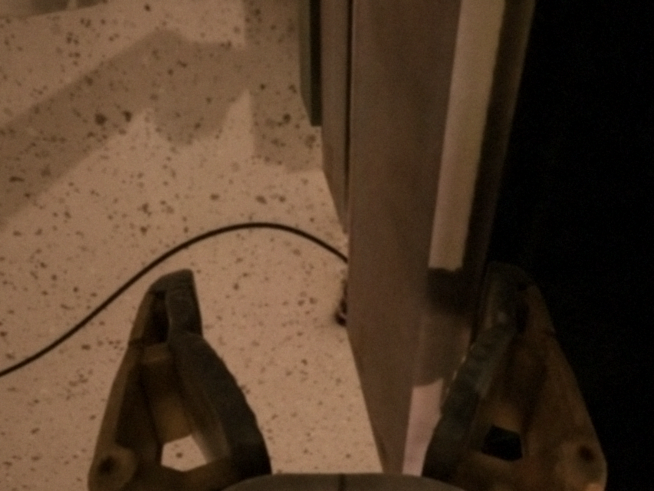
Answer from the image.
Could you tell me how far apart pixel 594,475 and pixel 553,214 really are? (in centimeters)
22.9 cm

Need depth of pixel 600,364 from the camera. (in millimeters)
258 mm

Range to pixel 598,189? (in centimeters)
29.7 cm

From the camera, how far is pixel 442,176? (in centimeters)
14.5 cm

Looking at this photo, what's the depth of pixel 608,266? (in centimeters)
32.6 cm

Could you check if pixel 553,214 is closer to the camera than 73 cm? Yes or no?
Yes

